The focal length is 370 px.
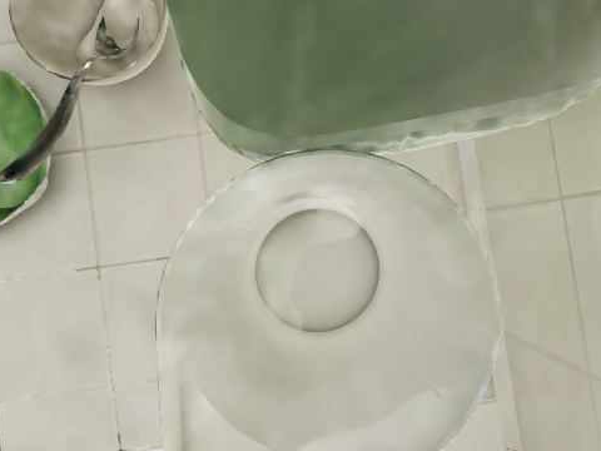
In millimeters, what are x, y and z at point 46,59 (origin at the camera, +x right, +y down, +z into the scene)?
(-211, -138, 316)

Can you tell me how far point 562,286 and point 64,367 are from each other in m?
0.42

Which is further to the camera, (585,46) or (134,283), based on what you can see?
(134,283)

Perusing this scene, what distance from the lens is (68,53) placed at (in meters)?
0.34

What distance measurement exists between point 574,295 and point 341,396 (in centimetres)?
16.0

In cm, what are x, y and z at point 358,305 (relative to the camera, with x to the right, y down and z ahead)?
(5.4, 7.4, 34.5)

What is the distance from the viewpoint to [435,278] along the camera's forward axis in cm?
20.6

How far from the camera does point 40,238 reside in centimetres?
35.8

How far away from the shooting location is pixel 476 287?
0.16m

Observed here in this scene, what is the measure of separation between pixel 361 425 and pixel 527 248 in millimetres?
187

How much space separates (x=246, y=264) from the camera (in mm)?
303

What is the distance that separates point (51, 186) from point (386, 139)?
34.5cm

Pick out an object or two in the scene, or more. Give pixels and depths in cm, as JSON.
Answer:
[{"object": "white container", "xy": [341, 340], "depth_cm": 31.2}, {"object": "metal utensil", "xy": [112, 50], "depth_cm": 34.2}]

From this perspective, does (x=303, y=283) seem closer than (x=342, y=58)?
No

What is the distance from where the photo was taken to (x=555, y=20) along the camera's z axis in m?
0.12

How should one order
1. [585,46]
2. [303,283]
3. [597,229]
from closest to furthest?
[585,46] → [597,229] → [303,283]

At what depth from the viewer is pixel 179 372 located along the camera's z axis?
16.2cm

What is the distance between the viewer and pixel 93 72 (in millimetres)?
340
